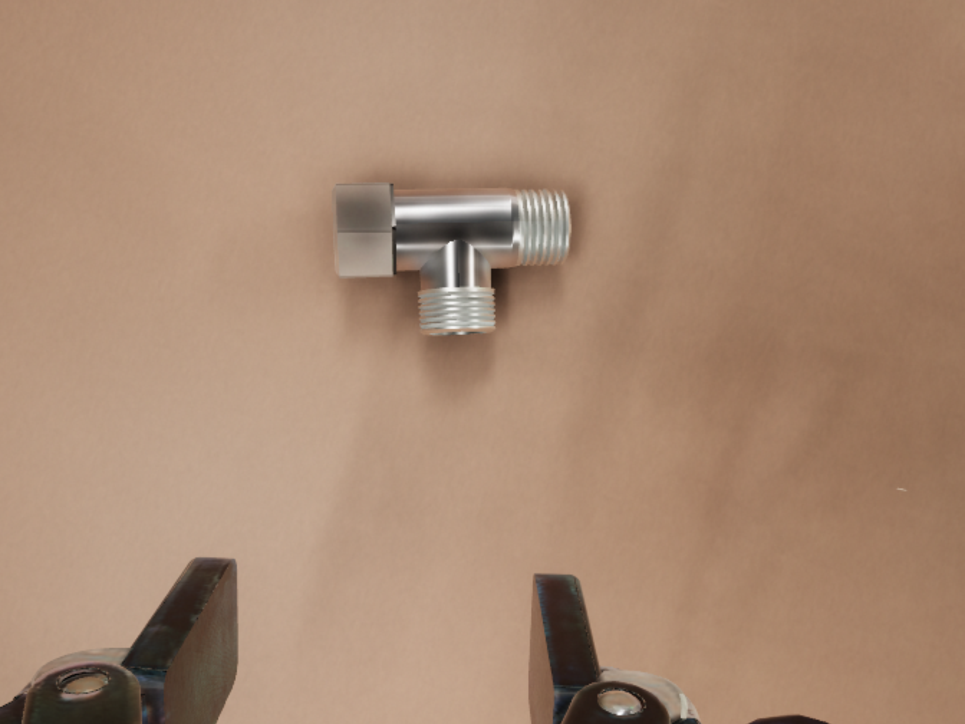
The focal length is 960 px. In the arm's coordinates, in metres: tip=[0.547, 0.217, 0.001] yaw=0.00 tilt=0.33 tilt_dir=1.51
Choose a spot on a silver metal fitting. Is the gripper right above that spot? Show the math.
Silver metal fitting: at (384, 227)
Where the gripper would land: (410, 563)
Gap right in the picture: about -0.008 m
Gap up in the picture: about 0.081 m
Picture right, in the arm's axes = (cos(yaw), sin(yaw)) = (cos(0.00), sin(0.00)) = (1.000, 0.000)
Picture up, in the arm's axes = (-sin(yaw), cos(yaw)) = (0.000, 1.000)
Move = gap right * picture right + gap up * picture up = -0.008 * (1.000, 0.000) + 0.081 * (0.000, 1.000) = (-0.008, 0.081) m
New position = tip + move = (0.547, 0.217) + (-0.008, 0.081) = (0.539, 0.298) m
Length of the move = sqrt((-0.008)^2 + 0.081^2) = 0.081 m
Lined up (within 0.02 m)? 0.081 >= 0.02, so no
